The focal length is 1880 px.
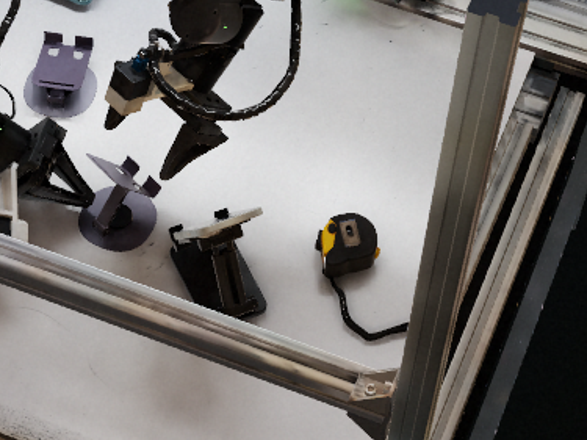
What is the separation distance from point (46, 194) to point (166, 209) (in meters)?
0.141

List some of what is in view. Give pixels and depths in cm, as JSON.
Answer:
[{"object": "purple-grey phone stand", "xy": [135, 213], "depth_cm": 207.5}]

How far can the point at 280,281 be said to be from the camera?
6.681ft

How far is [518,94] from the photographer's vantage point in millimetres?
2197

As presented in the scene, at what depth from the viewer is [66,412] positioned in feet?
6.356

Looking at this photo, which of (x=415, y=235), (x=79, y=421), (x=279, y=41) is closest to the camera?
(x=79, y=421)

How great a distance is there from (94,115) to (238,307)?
0.317 metres

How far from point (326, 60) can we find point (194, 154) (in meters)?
0.289

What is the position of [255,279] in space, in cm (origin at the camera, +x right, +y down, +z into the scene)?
(-4.1, 6.4, 203.6)

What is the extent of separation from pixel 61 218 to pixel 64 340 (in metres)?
0.155

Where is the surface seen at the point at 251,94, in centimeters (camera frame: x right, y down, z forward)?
(-4.9, -14.5, 217.4)

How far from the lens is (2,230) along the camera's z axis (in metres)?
1.968

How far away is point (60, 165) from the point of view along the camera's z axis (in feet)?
6.718

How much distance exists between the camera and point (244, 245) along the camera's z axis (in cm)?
206.0

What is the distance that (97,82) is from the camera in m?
2.176

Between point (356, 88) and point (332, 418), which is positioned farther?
point (356, 88)

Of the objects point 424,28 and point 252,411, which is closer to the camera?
point 252,411

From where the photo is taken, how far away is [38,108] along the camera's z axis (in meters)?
2.149
